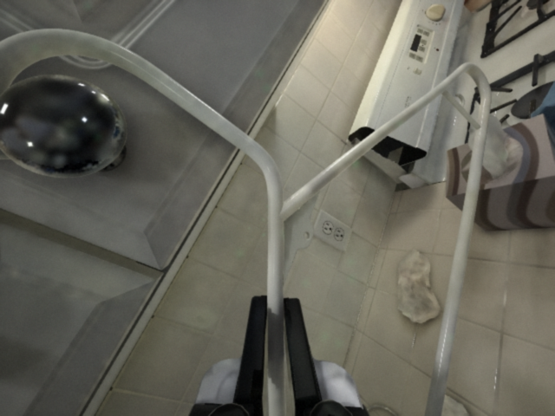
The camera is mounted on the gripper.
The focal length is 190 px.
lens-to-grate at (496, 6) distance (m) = 0.61
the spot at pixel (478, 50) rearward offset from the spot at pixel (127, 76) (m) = 0.52
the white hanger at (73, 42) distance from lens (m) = 0.07
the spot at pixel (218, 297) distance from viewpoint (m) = 0.37
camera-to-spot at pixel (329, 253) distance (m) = 0.47
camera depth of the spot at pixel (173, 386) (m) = 0.32
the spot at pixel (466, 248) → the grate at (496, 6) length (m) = 1.03
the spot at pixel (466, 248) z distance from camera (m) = 0.13
